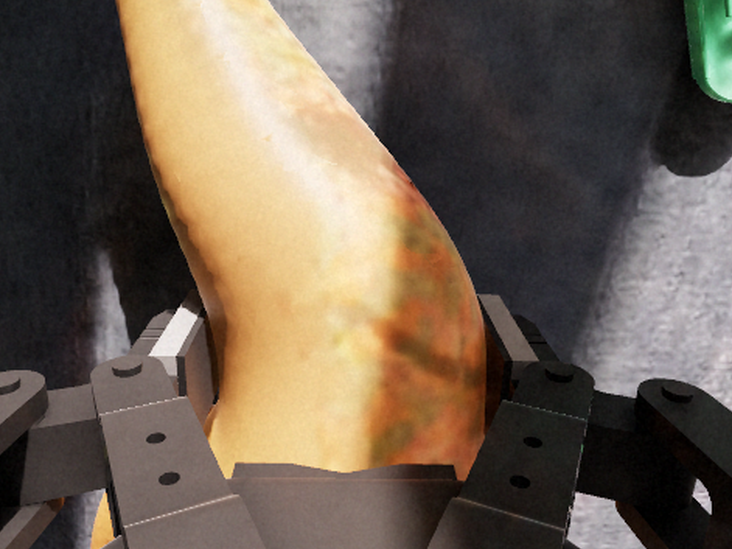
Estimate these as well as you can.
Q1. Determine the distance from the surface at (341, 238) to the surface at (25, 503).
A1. Roughly 6.9 cm.

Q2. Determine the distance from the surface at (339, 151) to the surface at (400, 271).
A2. Roughly 2.6 cm.

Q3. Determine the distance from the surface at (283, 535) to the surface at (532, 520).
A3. Roughly 2.9 cm.

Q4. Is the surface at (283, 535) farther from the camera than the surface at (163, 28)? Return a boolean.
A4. False

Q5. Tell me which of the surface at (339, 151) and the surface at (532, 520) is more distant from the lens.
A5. The surface at (339, 151).

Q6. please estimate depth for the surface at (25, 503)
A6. Roughly 10.4 cm.

